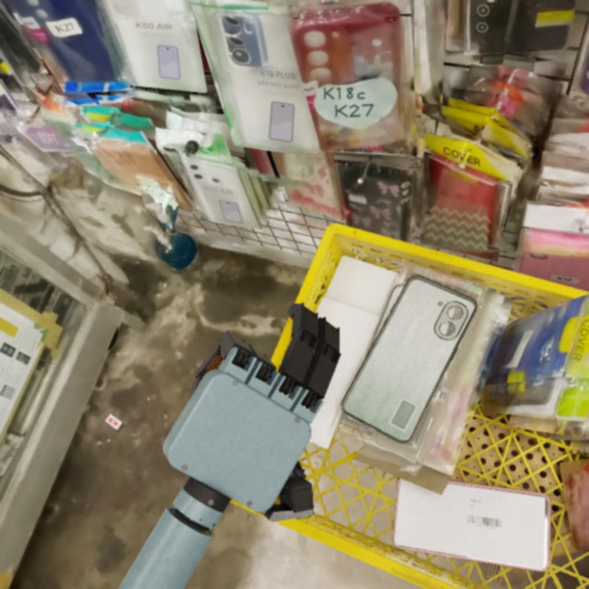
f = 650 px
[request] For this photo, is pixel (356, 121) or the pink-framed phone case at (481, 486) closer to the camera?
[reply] pixel (356, 121)
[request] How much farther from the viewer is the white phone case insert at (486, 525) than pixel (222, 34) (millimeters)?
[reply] 158 millimeters
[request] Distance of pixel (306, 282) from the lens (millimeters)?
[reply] 755 millimeters
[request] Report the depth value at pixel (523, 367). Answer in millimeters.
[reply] 665 millimeters
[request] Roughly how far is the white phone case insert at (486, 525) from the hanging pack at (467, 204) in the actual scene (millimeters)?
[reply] 374 millimeters
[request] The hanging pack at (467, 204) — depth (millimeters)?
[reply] 802 millimeters
